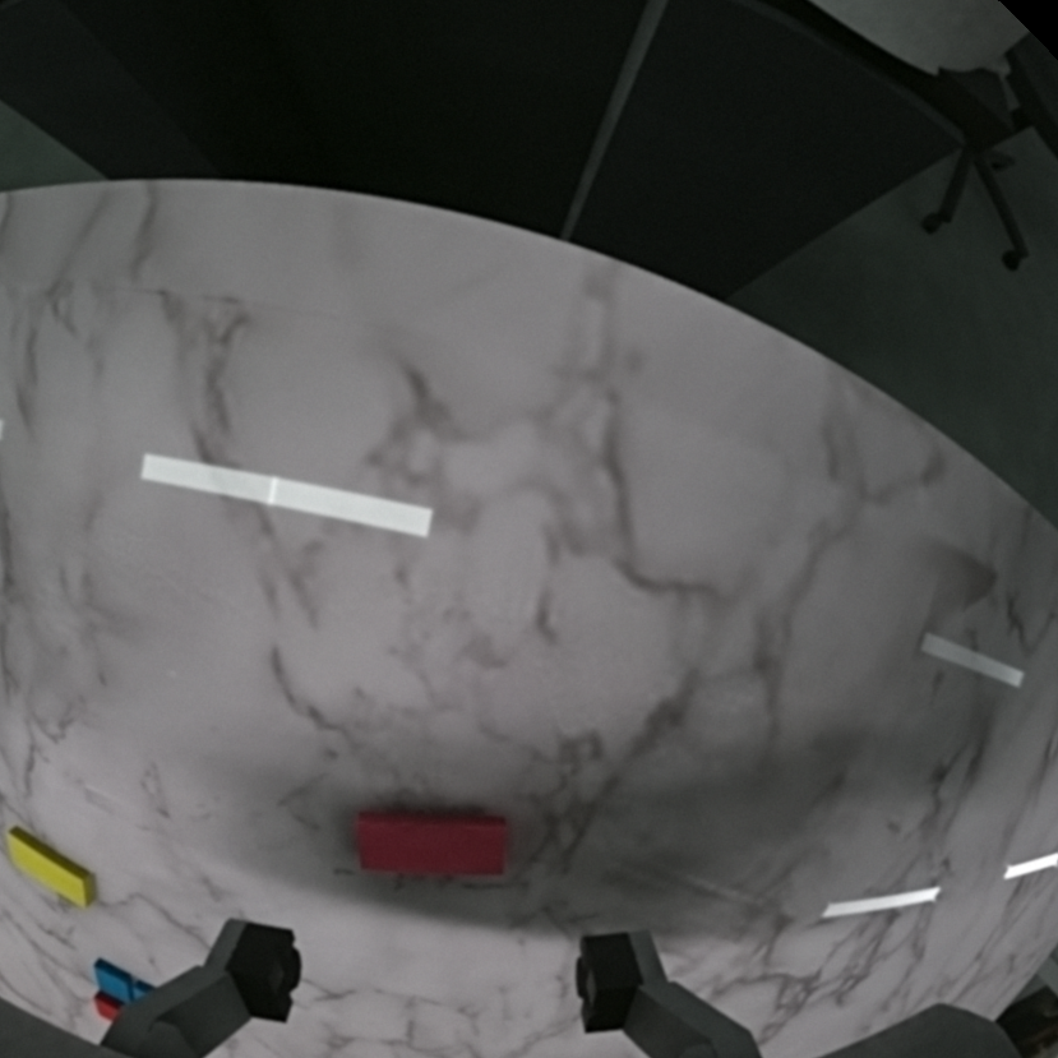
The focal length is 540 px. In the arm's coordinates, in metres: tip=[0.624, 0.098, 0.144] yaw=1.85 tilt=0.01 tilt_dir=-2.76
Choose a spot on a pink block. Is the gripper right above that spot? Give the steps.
Pink block: at (426, 850)
Spot straight below the gripper: (444, 839)
Error right in the picture ~ -0.005 m
Error up in the picture ~ -0.005 m
Picture right, in the arm's axes = (cos(yaw), sin(yaw)) = (cos(1.85), sin(1.85)) = (-0.276, 0.961)
Picture up, in the arm's axes = (-sin(yaw), cos(yaw)) = (-0.961, -0.276)
Move = error right * picture right + error up * picture up = -0.005 * (-0.276, 0.961) + (-0.005) * (-0.961, -0.276) = (0.006, -0.003) m
New position = tip + move = (0.624, 0.098) + (0.006, -0.003) = (0.630, 0.095) m
Distance to move = sqrt(0.006**2 + (-0.003)**2) = 0.007 m
Lined up (within 0.02 m)? 0.007 < 0.02, so yes
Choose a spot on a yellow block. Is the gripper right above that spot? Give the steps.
Yellow block: at (26, 851)
Spot straight below the gripper: (444, 839)
Error right in the picture ~ -0.178 m
Error up in the picture ~ -0.040 m
Picture right, in the arm's axes = (cos(yaw), sin(yaw)) = (cos(1.85), sin(1.85)) = (-0.276, 0.961)
Picture up, in the arm's axes = (-sin(yaw), cos(yaw)) = (-0.961, -0.276)
Move = error right * picture right + error up * picture up = -0.178 * (-0.276, 0.961) + (-0.040) * (-0.961, -0.276) = (0.088, -0.160) m
New position = tip + move = (0.624, 0.098) + (0.088, -0.160) = (0.712, -0.062) m
Distance to move = sqrt(0.088**2 + (-0.160)**2) = 0.183 m
Lined up (within 0.02 m)? 0.183 >= 0.02, so no
